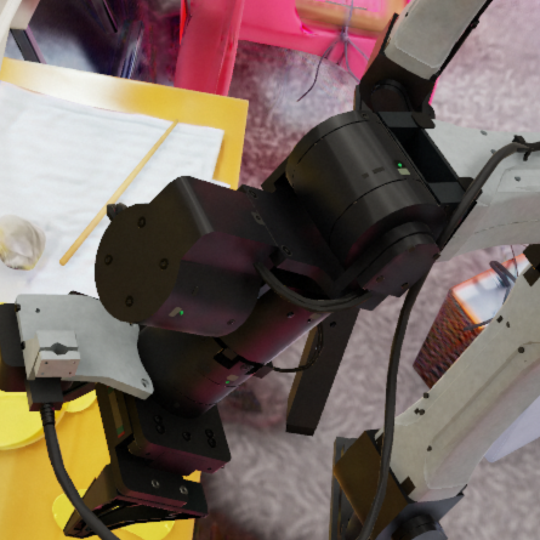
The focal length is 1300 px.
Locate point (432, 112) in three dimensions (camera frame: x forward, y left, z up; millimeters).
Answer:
(1324, -165, 160)

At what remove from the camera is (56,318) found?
2.208 ft

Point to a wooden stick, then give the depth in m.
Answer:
(131, 177), 1.305 m

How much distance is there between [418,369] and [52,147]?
2.370ft

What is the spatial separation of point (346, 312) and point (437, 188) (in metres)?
0.915

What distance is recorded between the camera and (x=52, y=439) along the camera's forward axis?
0.641 m

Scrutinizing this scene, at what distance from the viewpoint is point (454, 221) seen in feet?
2.067

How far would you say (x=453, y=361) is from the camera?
1.755 meters

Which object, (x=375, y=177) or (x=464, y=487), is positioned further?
(x=464, y=487)

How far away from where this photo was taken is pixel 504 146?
662 mm

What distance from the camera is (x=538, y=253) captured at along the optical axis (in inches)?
33.00

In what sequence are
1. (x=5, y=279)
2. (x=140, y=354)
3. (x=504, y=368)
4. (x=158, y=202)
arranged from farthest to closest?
(x=5, y=279), (x=504, y=368), (x=140, y=354), (x=158, y=202)

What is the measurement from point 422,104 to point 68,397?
0.638 metres

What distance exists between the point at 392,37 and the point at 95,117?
0.333 meters

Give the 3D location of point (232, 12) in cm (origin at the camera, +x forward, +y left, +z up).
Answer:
(177.5, 5.1, 34.9)

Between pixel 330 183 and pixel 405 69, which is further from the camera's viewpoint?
pixel 405 69

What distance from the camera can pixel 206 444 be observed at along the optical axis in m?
0.701

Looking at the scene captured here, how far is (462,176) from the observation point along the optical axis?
0.647 metres
